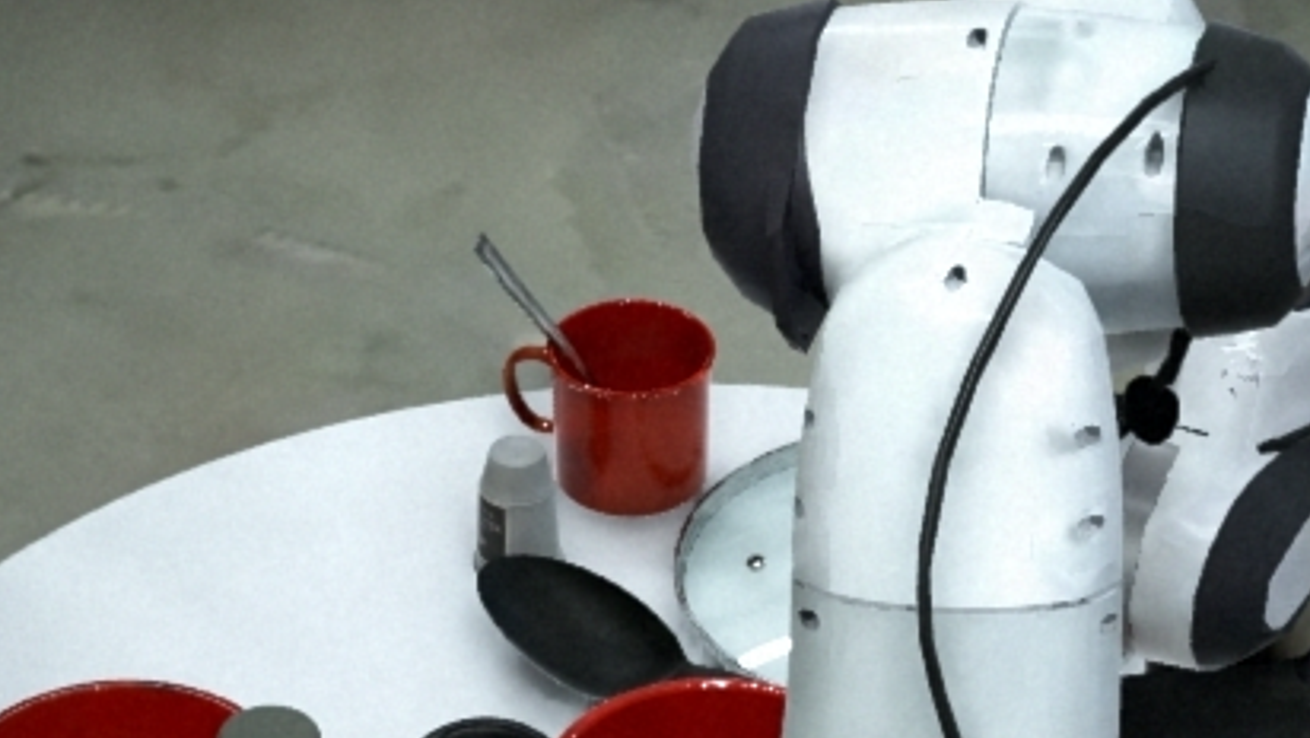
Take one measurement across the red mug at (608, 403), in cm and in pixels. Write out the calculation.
Actual size ≈ 11.0 cm
Opposite edges: (608, 302), (608, 514)
Size in pixels = 514 - 302 = 212 px
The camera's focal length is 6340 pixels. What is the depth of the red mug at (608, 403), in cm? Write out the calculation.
Depth = focal length · actual size / size in pixels = 6340 · 11.0 / 212 = 329.0 cm
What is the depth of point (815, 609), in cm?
206.9
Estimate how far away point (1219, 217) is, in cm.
207.7
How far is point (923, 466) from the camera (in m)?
2.03
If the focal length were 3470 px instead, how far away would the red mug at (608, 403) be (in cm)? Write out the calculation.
Depth = focal length · actual size / size in pixels = 3470 · 11.0 / 212 = 180.0 cm
